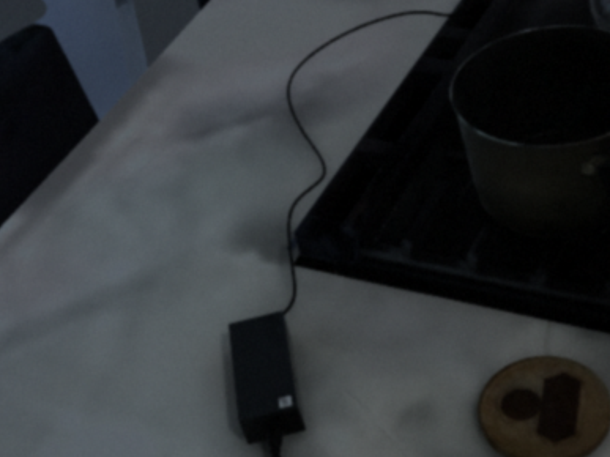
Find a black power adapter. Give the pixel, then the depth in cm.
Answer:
(268, 385), 93.1 cm

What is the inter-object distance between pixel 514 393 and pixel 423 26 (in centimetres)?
55.9

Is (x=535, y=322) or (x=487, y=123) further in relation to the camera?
(x=487, y=123)

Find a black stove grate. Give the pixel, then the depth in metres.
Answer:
[420, 229], 1.027 metres

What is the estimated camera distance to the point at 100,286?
3.656ft

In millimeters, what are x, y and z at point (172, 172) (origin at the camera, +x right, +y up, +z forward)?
(-139, 59, 1224)

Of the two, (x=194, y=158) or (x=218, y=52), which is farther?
(x=218, y=52)

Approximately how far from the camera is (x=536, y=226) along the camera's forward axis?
0.968m

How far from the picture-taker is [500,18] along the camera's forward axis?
1250mm

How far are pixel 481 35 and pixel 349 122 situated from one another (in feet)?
0.555

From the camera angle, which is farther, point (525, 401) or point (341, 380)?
point (341, 380)

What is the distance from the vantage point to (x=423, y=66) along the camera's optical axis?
3.969 feet

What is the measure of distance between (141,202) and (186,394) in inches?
10.88

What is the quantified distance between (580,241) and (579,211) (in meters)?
0.098

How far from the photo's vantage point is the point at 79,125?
1541 mm

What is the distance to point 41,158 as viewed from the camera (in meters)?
1.496

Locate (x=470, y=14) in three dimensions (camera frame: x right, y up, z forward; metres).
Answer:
(0.186, 0.240, 1.302)

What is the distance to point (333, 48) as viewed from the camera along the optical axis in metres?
1.335

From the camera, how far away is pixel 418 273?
1017 mm
